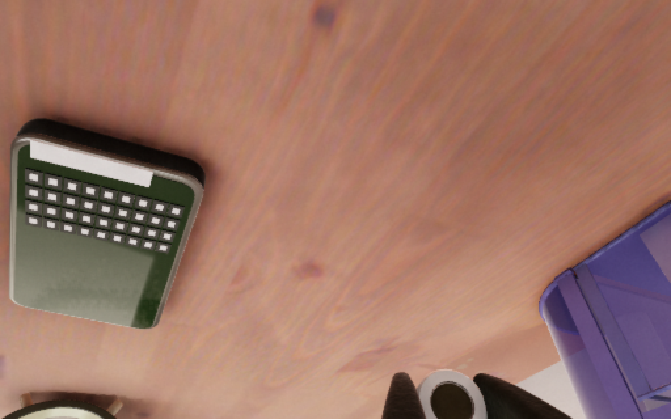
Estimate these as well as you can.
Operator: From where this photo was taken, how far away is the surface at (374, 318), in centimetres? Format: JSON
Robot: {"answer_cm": 24.1}
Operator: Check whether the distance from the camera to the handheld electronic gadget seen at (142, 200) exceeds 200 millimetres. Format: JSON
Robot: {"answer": false}
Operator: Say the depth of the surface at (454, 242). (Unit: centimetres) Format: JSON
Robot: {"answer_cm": 19.6}
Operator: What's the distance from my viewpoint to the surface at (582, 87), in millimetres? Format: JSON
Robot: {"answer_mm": 140}
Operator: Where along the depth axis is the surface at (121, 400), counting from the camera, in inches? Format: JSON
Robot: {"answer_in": 11.9}
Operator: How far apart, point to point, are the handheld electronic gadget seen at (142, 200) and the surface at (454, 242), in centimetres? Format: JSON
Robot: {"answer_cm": 12.4}
